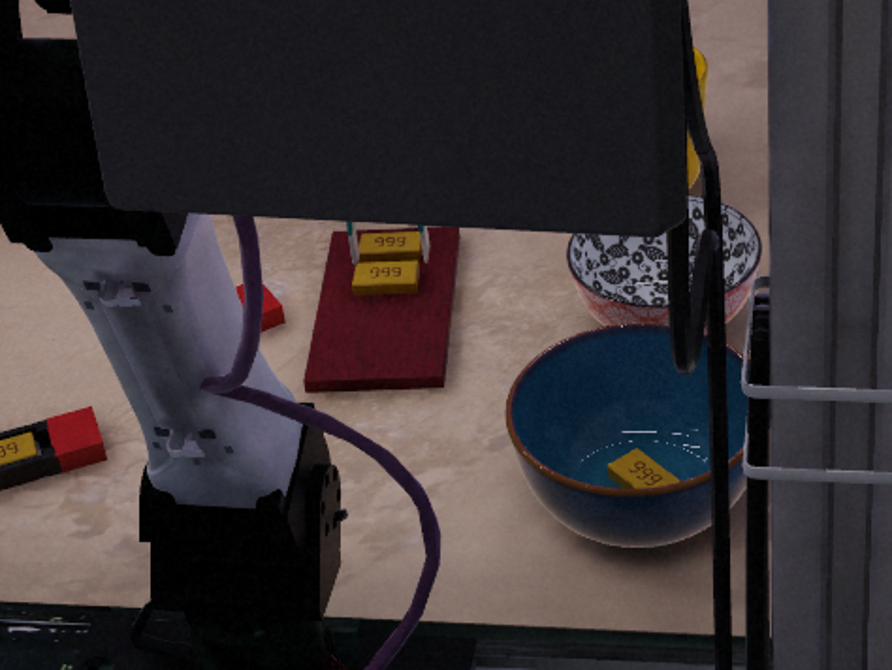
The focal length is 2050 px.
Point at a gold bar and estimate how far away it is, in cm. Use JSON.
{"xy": [377, 281], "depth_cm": 128.3}
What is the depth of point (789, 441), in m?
0.502
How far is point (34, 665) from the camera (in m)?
1.057
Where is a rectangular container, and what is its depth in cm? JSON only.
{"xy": [68, 445], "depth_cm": 118.2}
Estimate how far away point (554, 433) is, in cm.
114.7
